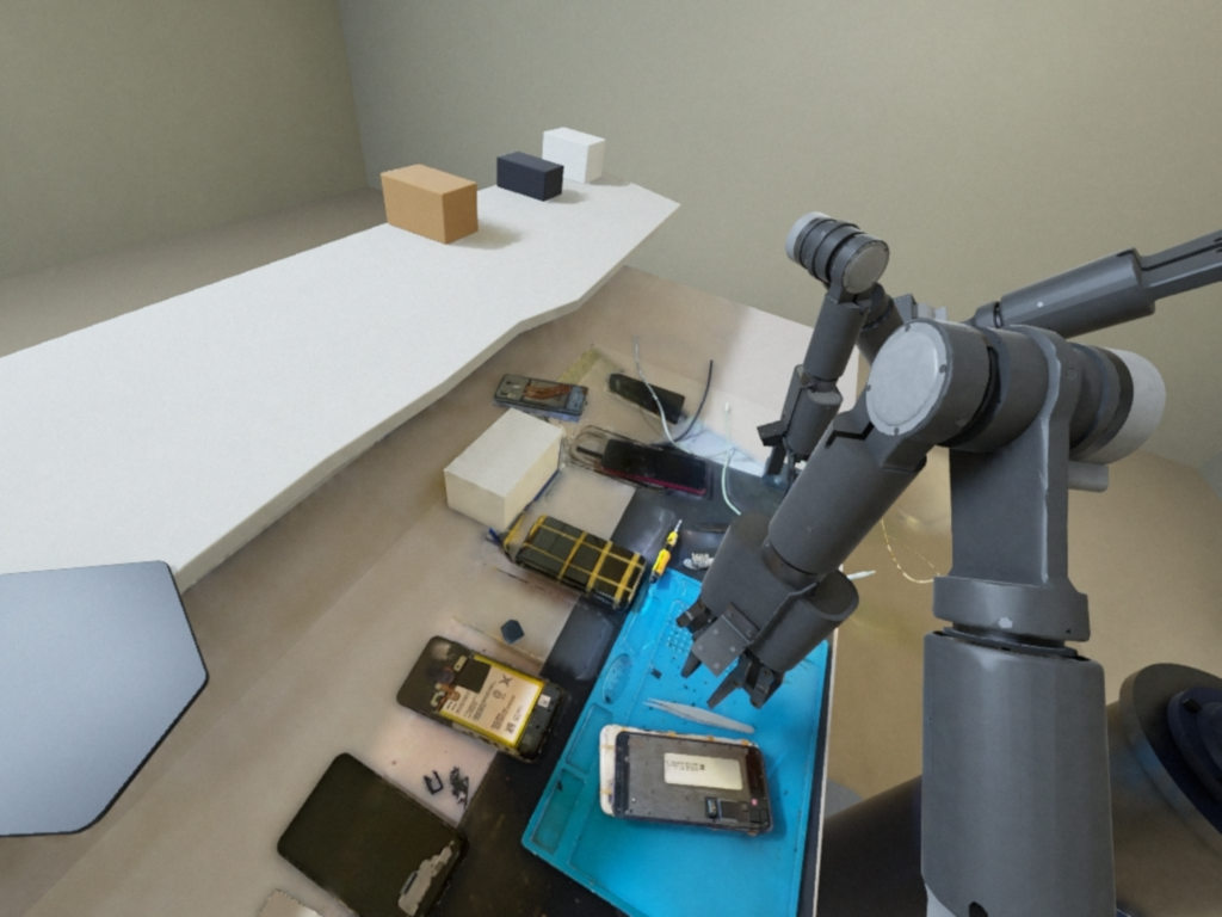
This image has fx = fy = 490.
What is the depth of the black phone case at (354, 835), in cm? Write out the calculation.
Actual size ~ 14.2 cm
Edges: (305, 801), (442, 897)
Apparent size = sqrt((442 - 305)**2 + (897 - 801)**2) = 167 px
Distance from the camera = focal length * actual size / apparent size = 490 * 14.2 / 167 = 41.7 cm
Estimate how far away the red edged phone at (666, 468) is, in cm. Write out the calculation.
Actual size ~ 16.4 cm
Edges: (603, 454), (705, 477)
Apparent size = sqrt((705 - 603)**2 + (477 - 454)**2) = 105 px
Distance from the camera = focal length * actual size / apparent size = 490 * 16.4 / 105 = 76.5 cm
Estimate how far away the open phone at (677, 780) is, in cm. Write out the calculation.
Actual size ~ 15.1 cm
Edges: (612, 773), (768, 790)
Apparent size = sqrt((768 - 612)**2 + (790 - 773)**2) = 157 px
Distance from the camera = focal length * actual size / apparent size = 490 * 15.1 / 157 = 47.1 cm
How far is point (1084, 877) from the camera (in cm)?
16.9
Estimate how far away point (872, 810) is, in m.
0.725
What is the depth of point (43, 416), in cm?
39.2
